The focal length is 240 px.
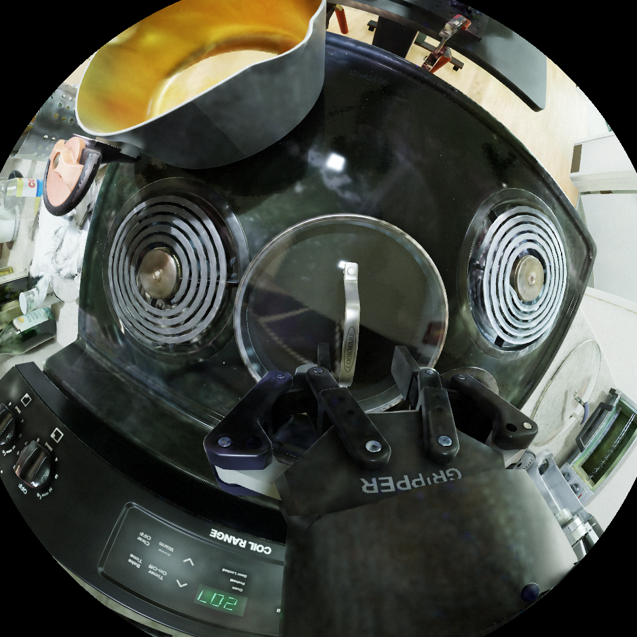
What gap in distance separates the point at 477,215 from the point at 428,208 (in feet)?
0.213

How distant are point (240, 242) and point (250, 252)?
16mm

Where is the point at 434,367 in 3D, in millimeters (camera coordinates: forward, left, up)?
(284, -150, -62)

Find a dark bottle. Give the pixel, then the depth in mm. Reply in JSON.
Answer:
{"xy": [47, 323], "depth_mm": 295}

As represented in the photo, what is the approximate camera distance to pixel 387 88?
18.6 cm

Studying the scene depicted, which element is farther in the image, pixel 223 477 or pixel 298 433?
pixel 298 433

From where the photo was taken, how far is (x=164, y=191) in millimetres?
226

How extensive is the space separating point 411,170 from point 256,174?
0.168m

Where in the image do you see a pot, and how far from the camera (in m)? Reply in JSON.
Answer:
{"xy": [215, 75], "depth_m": 0.168}

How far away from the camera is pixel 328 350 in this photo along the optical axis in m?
0.149

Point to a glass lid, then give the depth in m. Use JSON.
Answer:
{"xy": [550, 415], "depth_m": 0.345}

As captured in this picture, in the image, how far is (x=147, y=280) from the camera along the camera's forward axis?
24.6 centimetres

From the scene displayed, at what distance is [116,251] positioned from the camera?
23.5 centimetres

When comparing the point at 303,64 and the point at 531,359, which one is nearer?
the point at 303,64

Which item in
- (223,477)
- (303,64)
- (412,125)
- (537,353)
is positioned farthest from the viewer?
(537,353)

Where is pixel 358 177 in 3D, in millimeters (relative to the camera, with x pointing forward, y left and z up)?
(223, -42, 148)

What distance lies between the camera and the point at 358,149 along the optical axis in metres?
0.214

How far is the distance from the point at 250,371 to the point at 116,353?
246 millimetres

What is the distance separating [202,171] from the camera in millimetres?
220

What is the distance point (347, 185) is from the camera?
226 millimetres
